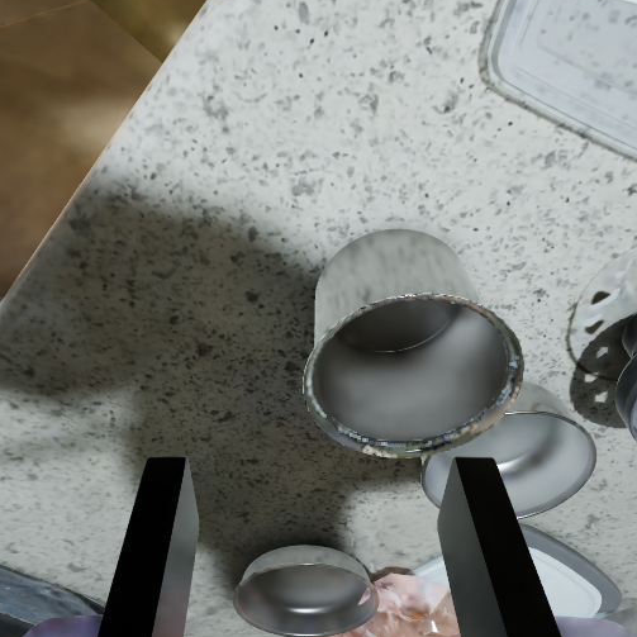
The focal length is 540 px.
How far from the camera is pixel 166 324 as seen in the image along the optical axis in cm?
33.3

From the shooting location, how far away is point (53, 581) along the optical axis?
50.7 centimetres

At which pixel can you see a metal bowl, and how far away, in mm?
(303,604), 534 mm

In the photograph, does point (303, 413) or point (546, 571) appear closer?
point (303, 413)

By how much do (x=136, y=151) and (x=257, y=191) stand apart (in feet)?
0.213

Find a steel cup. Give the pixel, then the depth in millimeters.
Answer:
(374,379), 327 millimeters

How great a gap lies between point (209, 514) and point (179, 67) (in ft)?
1.139

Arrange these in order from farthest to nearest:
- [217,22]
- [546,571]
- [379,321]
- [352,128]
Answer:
[546,571]
[379,321]
[352,128]
[217,22]

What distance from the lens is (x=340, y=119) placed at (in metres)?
0.265

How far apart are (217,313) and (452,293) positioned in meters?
0.150

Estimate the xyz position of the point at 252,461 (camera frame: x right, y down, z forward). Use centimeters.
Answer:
(-5.1, 11.1, 40.9)

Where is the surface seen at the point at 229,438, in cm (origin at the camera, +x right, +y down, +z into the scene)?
(-6.6, 9.0, 39.4)

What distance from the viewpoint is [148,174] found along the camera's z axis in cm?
27.8

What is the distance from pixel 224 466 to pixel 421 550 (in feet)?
0.663

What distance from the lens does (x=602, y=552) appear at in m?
0.488

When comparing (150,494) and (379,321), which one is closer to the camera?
(150,494)

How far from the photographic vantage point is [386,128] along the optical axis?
268mm

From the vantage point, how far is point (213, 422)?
15.12 inches

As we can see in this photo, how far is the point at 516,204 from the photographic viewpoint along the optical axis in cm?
29.3
